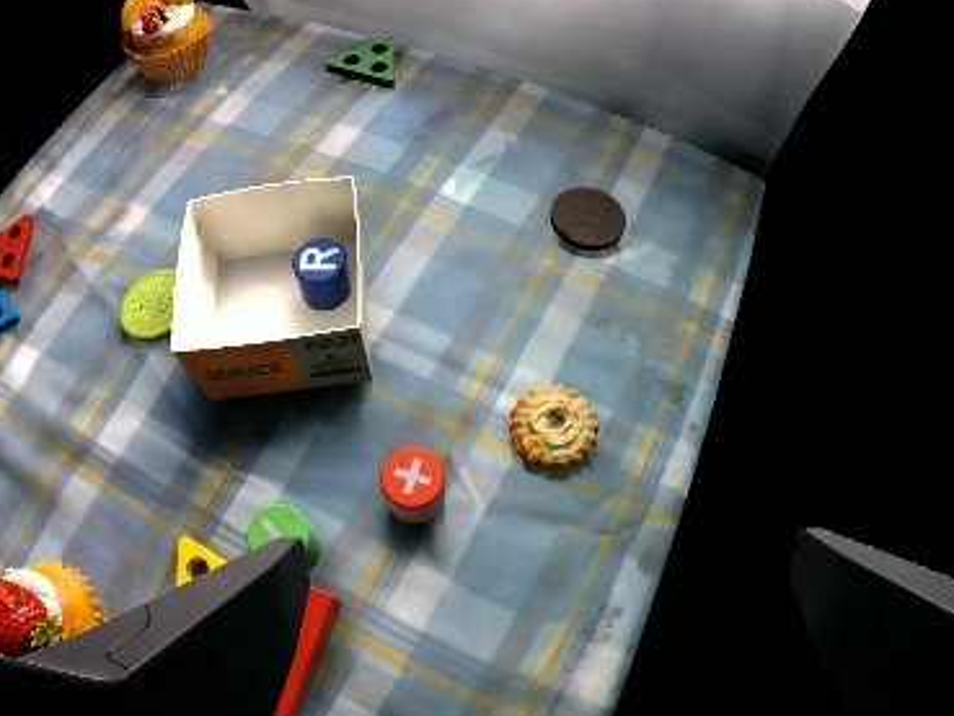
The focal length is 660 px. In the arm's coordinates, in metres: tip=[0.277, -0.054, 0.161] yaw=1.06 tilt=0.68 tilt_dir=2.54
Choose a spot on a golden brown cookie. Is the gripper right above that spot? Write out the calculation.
Golden brown cookie: at (546, 425)
Going straight down, the gripper lands at: (490, 629)
Offset right in the image ≈ 0.027 m
Offset up in the image ≈ 0.095 m
Image right, in the arm's axes = (cos(yaw), sin(yaw)) = (cos(1.06), sin(1.06)) = (0.489, 0.872)
Image up, in the arm's axes = (-sin(yaw), cos(yaw)) = (-0.872, 0.489)
Move = offset right · image right + offset up · image up = 0.027 · (0.489, 0.872) + 0.095 · (-0.872, 0.489) = (-0.070, 0.070) m
New position = tip + move = (0.277, -0.054) + (-0.070, 0.070) = (0.207, 0.016) m
Distance to move = √((-0.070)² + 0.070²) = 0.099 m
Lined up (within 0.02 m)? 0.099 ≥ 0.02, so no
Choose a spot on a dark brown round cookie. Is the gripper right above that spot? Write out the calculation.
Dark brown round cookie: at (593, 228)
Going straight down, the gripper lands at: (490, 629)
Offset right in the image ≈ 0.058 m
Offset up in the image ≈ 0.218 m
Image right, in the arm's axes = (cos(yaw), sin(yaw)) = (cos(1.06), sin(1.06)) = (0.489, 0.872)
Image up, in the arm's axes = (-sin(yaw), cos(yaw)) = (-0.872, 0.489)
Move = offset right · image right + offset up · image up = 0.058 · (0.489, 0.872) + 0.218 · (-0.872, 0.489) = (-0.162, 0.157) m
New position = tip + move = (0.277, -0.054) + (-0.162, 0.157) = (0.115, 0.103) m
Distance to move = √((-0.162)² + 0.157²) = 0.226 m
Lined up (within 0.02 m)? 0.226 ≥ 0.02, so no
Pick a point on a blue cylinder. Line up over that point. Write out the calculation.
Blue cylinder: at (311, 259)
Going straight down, the gripper lands at: (490, 629)
Offset right in the image ≈ -0.092 m
Offset up in the image ≈ 0.173 m
Image right, in the arm's axes = (cos(yaw), sin(yaw)) = (cos(1.06), sin(1.06)) = (0.489, 0.872)
Image up, in the arm's axes = (-sin(yaw), cos(yaw)) = (-0.872, 0.489)
Move = offset right · image right + offset up · image up = -0.092 · (0.489, 0.872) + 0.173 · (-0.872, 0.489) = (-0.196, 0.004) m
New position = tip + move = (0.277, -0.054) + (-0.196, 0.004) = (0.081, -0.050) m
Distance to move = √((-0.196)² + 0.004²) = 0.196 m
Lined up before the move (within 0.02 m)? 0.196 ≥ 0.02, so no
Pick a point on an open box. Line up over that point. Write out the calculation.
Open box: at (259, 239)
Going straight down, the gripper lands at: (490, 629)
Offset right in the image ≈ -0.128 m
Offset up in the image ≈ 0.198 m
Image right, in the arm's axes = (cos(yaw), sin(yaw)) = (cos(1.06), sin(1.06)) = (0.489, 0.872)
Image up, in the arm's axes = (-sin(yaw), cos(yaw)) = (-0.872, 0.489)
Move = offset right · image right + offset up · image up = -0.128 · (0.489, 0.872) + 0.198 · (-0.872, 0.489) = (-0.235, -0.015) m
New position = tip + move = (0.277, -0.054) + (-0.235, -0.015) = (0.042, -0.069) m
Distance to move = √((-0.235)² + (-0.015)²) = 0.235 m
Lined up before the move (within 0.02 m)? 0.235 ≥ 0.02, so no
